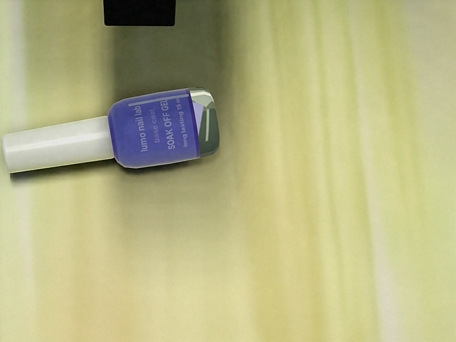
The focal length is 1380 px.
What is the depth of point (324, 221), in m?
0.56
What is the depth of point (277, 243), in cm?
56.2
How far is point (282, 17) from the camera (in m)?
0.58
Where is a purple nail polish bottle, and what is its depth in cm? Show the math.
Location: (190, 133)
Endpoints: (110, 136), (217, 118)
Size in pixels = √((217 - 110)² + (136 - 118)²) = 109 px
Physical size ≈ 4.3 cm
Distance from the camera = focal length · physical size / size in pixels = 1380 · 4.3 / 109 = 54.4 cm
